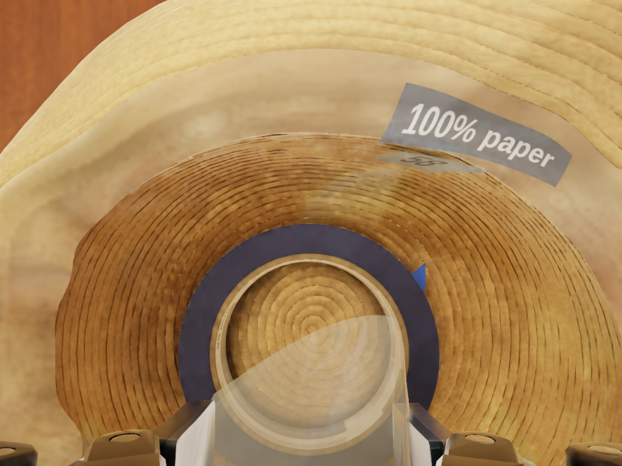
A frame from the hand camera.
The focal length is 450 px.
Operator: What is the distance between the camera and the blue tape roll seen at (423, 341)?
Robot: About 7.4 inches.
Operator: Can you tell me which is farther away, pixel (44, 315) or pixel (271, 246)?
Robot: Pixel (271, 246).
Operator: Measure the straight-line distance from pixel (162, 77) to the blue tape roll seen at (423, 341).
Robot: About 5.5 inches.
Operator: which one closer to camera, pixel (413, 458) or pixel (31, 151)?
Robot: Pixel (413, 458).
Operator: distance from camera to pixel (162, 77)?
Robot: About 5.0 inches.
Operator: Taking 2 inches as the threshold, is pixel (11, 432) beyond it from the camera? Reply YES or NO.
Robot: YES.
Operator: Where along the depth axis is pixel (611, 401), counting from the camera?
Robot: About 6.1 inches.
